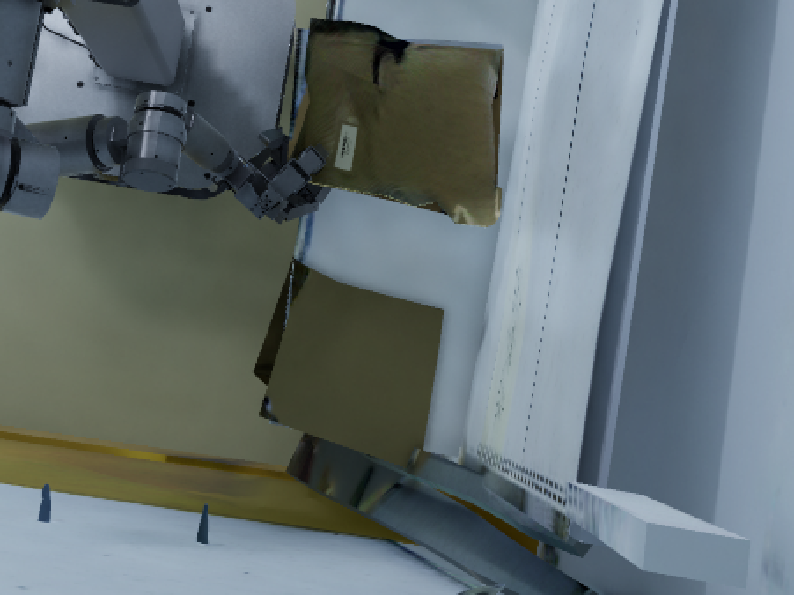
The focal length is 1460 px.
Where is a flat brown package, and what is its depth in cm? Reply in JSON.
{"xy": [397, 143], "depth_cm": 195.7}
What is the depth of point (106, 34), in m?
2.420
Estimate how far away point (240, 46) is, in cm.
282.4
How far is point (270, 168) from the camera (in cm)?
203.0
